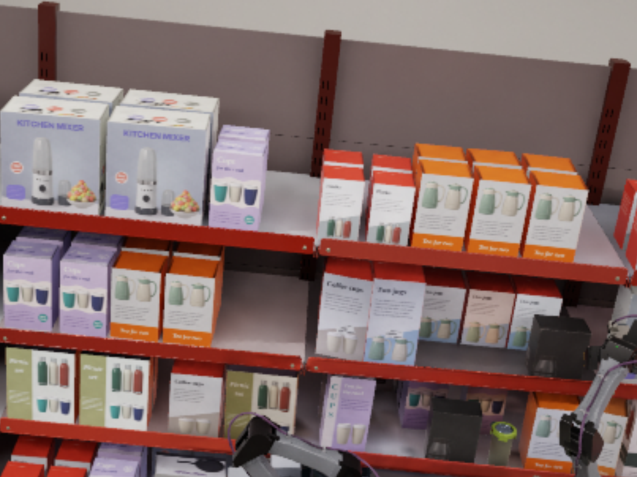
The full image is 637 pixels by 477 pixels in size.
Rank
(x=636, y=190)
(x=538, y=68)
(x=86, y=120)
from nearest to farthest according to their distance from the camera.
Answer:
1. (x=86, y=120)
2. (x=636, y=190)
3. (x=538, y=68)

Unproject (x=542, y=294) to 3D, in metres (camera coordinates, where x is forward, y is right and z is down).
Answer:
(3.005, 0.660, 0.165)

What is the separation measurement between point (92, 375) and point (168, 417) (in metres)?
0.291

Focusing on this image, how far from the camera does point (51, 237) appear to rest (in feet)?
9.609

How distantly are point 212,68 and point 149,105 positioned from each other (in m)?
0.356

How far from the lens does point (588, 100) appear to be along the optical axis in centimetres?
310.5

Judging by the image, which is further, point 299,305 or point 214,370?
point 299,305

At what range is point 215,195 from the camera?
271.7 cm

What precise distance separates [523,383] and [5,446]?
174.9cm

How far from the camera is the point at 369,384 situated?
2.931 m

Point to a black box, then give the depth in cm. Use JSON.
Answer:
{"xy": [443, 433], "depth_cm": 300.1}

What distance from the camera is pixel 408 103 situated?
3119 mm

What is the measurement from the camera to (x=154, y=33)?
9.986ft

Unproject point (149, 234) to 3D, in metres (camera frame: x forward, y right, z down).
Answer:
(2.734, -0.456, -0.011)

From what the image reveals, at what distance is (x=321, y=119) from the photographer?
10.242ft

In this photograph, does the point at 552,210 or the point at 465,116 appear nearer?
the point at 552,210

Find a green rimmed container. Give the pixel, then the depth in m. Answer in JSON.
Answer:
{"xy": [501, 450], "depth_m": 3.010}

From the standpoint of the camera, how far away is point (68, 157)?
8.797 ft

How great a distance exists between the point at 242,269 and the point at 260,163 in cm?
75.6
